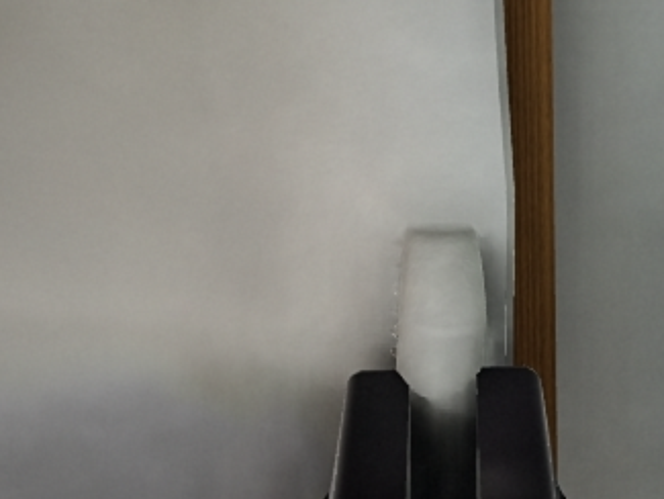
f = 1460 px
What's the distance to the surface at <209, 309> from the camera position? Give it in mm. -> 161 mm.
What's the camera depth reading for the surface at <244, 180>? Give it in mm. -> 158 mm.
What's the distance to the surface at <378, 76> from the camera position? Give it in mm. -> 153 mm.
